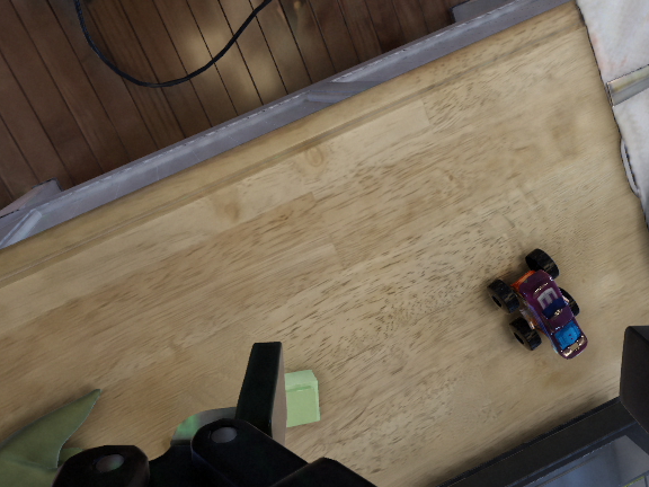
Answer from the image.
Figure out the depth difference between the spot at pixel column 290, row 115 and the closer toy monster truck near column 539, row 313
I need it in mm.

337 millimeters

How much more distant from the viewpoint is the spot at pixel column 224, row 99 than the spot at pixel column 317, row 334 (mm)?

824 millimeters

between the spot at pixel column 157, row 301 and the spot at pixel column 639, row 165 which is further from camera

the spot at pixel column 639, row 165

